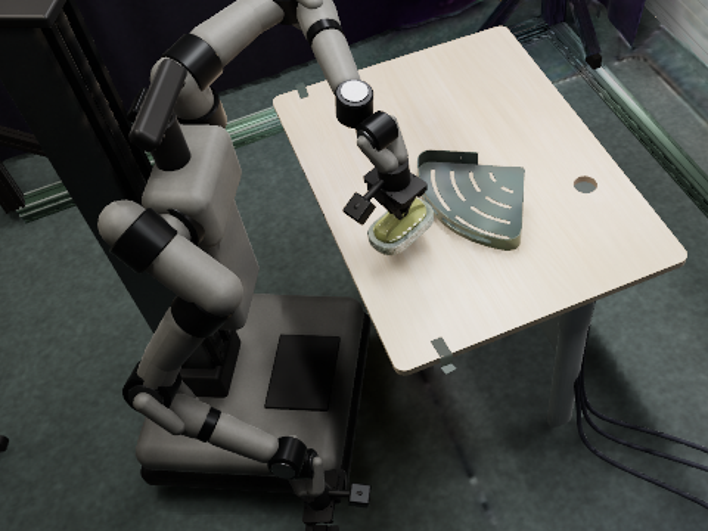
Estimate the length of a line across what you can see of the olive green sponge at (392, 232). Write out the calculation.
Physical size ≈ 13.9 cm
Endpoints: (373, 248), (429, 203)
Size in pixels = √((429 - 373)² + (248 - 203)²) = 72 px
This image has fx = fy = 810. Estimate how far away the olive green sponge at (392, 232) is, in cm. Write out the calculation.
Distance = focal length × physical size / size in pixels = 810 × 13.9 / 72 = 156.4 cm
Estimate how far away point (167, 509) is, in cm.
195.7
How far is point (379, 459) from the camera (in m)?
2.004
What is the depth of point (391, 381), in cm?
213.4
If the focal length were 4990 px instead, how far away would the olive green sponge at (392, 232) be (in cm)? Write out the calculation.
Distance = focal length × physical size / size in pixels = 4990 × 13.9 / 72 = 963.3 cm
